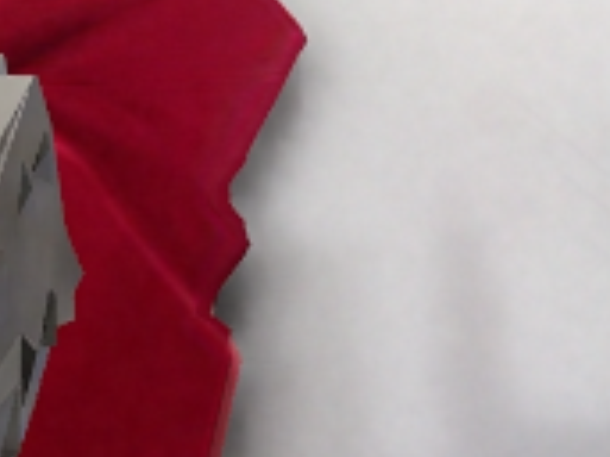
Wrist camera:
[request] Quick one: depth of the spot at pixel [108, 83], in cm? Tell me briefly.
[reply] Somewhere near 20.9 centimeters.
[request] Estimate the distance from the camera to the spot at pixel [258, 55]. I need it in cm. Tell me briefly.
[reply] Close to 21.7 centimeters.
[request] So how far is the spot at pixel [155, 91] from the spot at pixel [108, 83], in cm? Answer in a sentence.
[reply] I'd say 0.7 centimeters.
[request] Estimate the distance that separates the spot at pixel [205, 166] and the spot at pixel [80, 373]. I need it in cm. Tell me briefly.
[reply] Looks like 4.3 centimeters.
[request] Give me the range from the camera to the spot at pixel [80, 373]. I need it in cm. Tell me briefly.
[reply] 16.9 centimeters, roughly.
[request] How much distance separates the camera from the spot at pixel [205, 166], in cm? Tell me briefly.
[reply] 20.0 centimeters or so.
